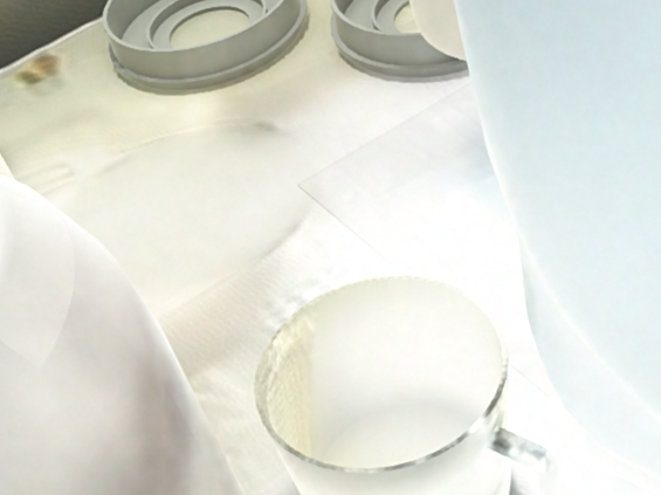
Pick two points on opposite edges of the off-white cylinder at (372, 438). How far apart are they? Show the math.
Real span ~ 8.2 cm
Endpoints: (289, 473), (509, 381)
Apparent span = sqrt((509 - 289)**2 + (473 - 381)**2) = 238 px
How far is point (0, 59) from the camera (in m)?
0.737
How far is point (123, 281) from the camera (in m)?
0.241
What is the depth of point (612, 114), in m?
0.180
